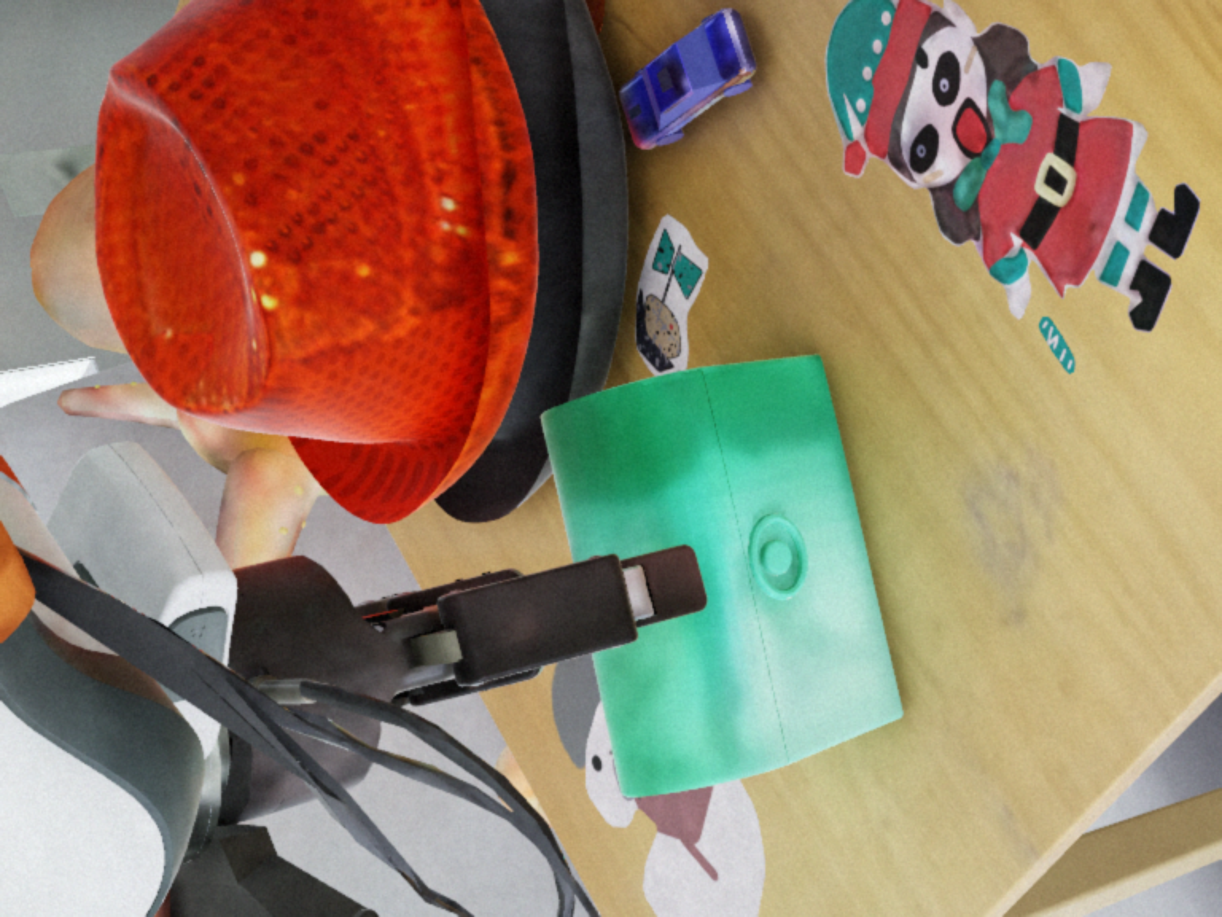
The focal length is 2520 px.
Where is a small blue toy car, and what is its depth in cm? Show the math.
Pixel: (670, 81)
Edge pixels: (666, 49), (708, 108)
Apparent span = √((708 - 666)² + (108 - 49)²) = 72 px
True span ≈ 2.5 cm
Distance = focal length × true span / apparent span = 2520 × 2.5 / 72 = 87.5 cm
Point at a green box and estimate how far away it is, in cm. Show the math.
Pixel: (815, 651)
Edge pixels: (676, 372), (766, 771)
Apparent span = √((766 - 676)² + (771 - 372)²) = 409 px
True span ≈ 13.4 cm
Distance = focal length × true span / apparent span = 2520 × 13.4 / 409 = 82.6 cm
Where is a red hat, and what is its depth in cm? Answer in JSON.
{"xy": [358, 303], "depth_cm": 90.3}
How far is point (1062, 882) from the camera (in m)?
1.06
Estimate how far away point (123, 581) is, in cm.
69.2
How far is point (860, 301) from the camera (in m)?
0.85
